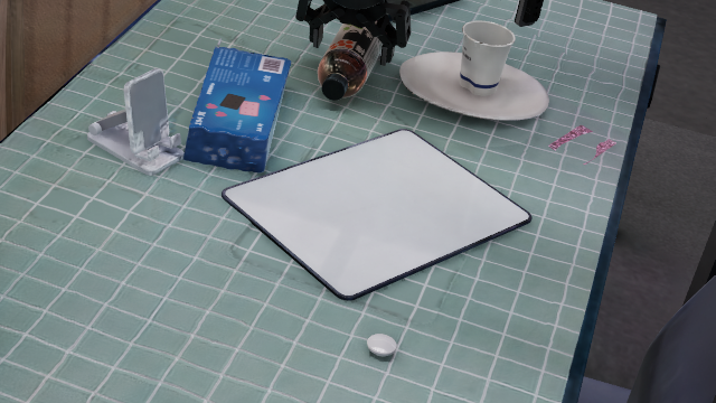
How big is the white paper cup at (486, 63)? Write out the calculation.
Actual span ≈ 10.0 cm
Edges: (485, 96), (489, 21)
Span in the image = √((489 - 485)² + (96 - 21)²) = 75 px
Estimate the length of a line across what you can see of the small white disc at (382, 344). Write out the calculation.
Actual span ≈ 3.0 cm
Edges: (366, 344), (397, 344)
Span in the image = 397 - 366 = 31 px
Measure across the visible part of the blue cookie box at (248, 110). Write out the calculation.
Actual span ≈ 9.6 cm
Edges: (198, 98), (277, 118)
Span in the image = √((277 - 198)² + (118 - 98)²) = 81 px
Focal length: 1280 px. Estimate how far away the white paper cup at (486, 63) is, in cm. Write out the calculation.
Distance = focal length · actual span / span in the image = 1280 · 10.0 / 75 = 170.7 cm
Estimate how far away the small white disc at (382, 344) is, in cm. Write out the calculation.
Distance = focal length · actual span / span in the image = 1280 · 3.0 / 31 = 123.9 cm
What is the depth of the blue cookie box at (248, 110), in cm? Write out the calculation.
Distance = focal length · actual span / span in the image = 1280 · 9.6 / 81 = 151.7 cm
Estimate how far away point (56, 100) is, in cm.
153.1
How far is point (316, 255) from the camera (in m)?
1.355
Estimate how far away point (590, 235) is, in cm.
147.5
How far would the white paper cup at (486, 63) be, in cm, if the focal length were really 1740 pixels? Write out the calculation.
Distance = focal length · actual span / span in the image = 1740 · 10.0 / 75 = 232.0 cm
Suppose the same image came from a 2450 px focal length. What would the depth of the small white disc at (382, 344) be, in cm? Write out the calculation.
Distance = focal length · actual span / span in the image = 2450 · 3.0 / 31 = 237.1 cm
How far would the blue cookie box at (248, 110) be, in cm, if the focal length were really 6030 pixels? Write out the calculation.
Distance = focal length · actual span / span in the image = 6030 · 9.6 / 81 = 714.7 cm
